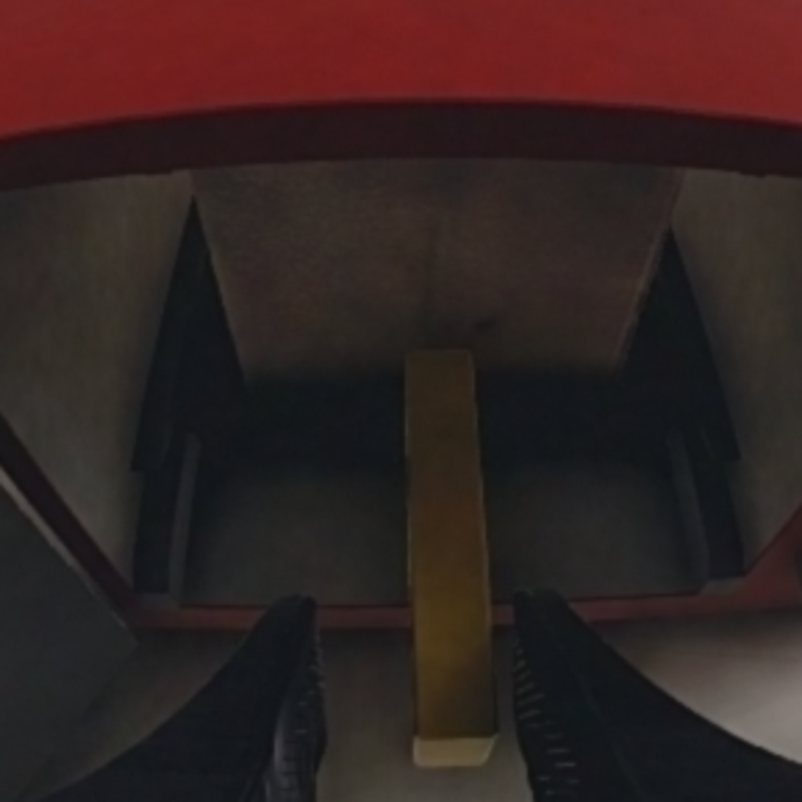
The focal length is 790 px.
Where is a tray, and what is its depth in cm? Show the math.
Location: (437, 381)
Endpoints: (415, 762), (438, 350)
Apparent size = √((438 - 415)² + (762 - 350)²) = 413 px
True size ≈ 7.0 cm
Distance = focal length × true size / apparent size = 790 × 7.0 / 413 = 13.4 cm
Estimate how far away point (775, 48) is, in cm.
6.6
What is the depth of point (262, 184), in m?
0.116
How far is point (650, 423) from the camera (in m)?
0.159
